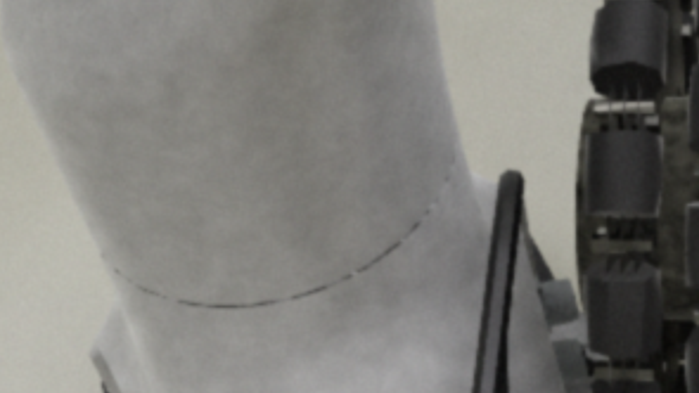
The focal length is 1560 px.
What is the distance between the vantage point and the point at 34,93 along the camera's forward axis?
38.0cm

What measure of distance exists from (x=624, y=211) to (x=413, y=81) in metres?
0.061

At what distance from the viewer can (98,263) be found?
66.4 cm

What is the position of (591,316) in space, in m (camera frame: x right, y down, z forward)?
(0.061, 0.030, 0.399)

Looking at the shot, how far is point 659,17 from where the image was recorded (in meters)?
0.406

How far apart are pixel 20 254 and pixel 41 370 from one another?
0.070m

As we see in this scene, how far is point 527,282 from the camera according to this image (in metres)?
0.470

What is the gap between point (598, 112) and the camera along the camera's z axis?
0.401 metres

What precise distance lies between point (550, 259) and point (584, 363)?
114mm

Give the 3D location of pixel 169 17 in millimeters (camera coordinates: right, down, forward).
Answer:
(-40, -40, 348)

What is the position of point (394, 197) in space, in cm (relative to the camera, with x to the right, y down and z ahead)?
(1.2, 0.0, 40.4)

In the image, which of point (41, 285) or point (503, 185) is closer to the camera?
point (503, 185)

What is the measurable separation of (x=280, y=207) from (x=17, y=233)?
330 mm

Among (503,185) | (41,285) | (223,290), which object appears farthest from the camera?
(41,285)

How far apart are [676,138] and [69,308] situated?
294mm

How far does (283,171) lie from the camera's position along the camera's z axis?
377 millimetres

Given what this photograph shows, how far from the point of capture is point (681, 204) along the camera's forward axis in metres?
0.447

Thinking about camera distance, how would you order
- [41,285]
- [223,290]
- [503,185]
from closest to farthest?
[503,185]
[223,290]
[41,285]

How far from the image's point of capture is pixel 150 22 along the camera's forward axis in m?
0.351

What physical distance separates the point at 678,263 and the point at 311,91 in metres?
0.142

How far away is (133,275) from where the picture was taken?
1.375ft

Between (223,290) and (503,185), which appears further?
(223,290)
